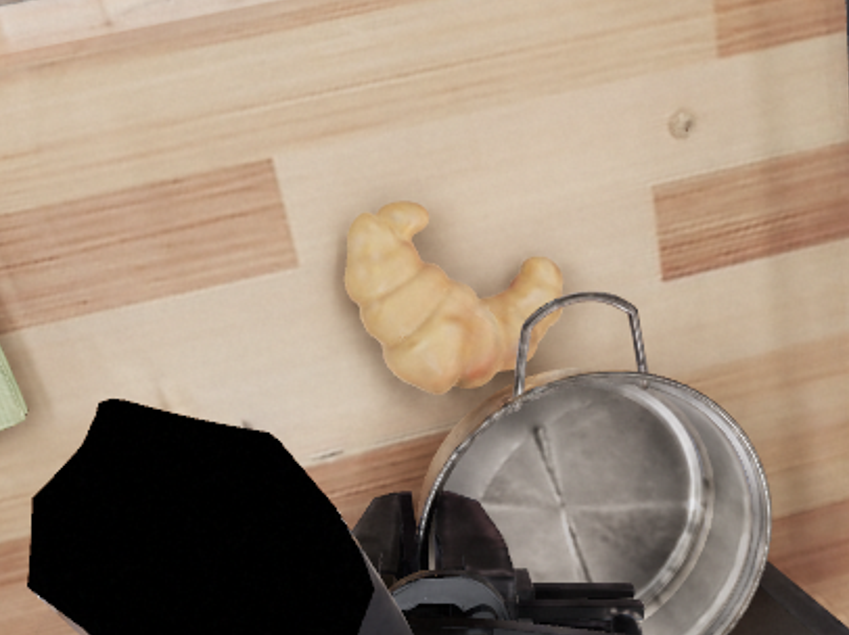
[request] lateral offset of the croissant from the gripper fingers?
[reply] left by 1.2 cm
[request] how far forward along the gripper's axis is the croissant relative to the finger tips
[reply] about 0.8 cm
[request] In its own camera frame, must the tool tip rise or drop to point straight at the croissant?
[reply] up
